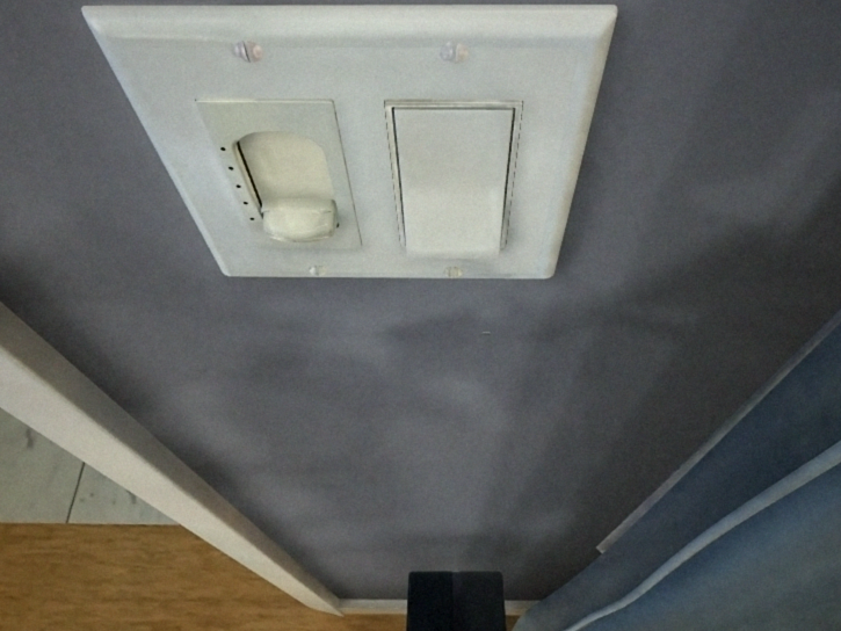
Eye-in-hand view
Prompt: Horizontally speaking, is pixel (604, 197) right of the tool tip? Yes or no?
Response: yes

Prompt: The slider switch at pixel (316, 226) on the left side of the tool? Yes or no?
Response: yes

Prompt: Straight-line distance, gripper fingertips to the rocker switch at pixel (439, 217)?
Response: about 12.7 cm

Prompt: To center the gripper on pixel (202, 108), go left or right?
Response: left

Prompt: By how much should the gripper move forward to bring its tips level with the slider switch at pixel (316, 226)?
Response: about 12.5 cm

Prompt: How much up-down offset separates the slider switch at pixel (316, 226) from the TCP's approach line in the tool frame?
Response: up by 1.7 cm

